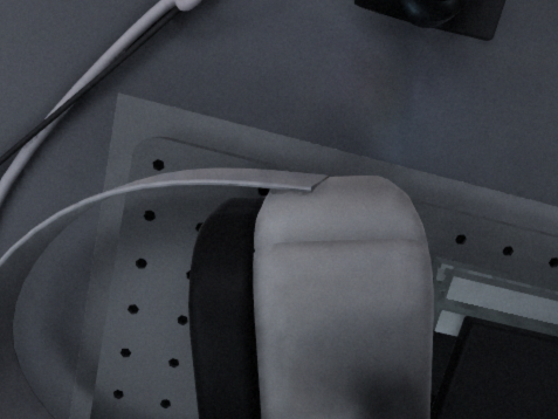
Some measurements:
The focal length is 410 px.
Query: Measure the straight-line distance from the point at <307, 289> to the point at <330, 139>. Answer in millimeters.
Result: roughly 110 mm
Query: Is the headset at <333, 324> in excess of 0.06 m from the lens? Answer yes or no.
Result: yes
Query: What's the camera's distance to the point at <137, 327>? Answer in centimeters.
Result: About 22.3 cm.
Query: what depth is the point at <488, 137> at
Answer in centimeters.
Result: Depth: 20.0 cm.
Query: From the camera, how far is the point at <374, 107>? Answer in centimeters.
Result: 20.2 cm from the camera.
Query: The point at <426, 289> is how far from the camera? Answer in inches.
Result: I'd say 4.5 in.
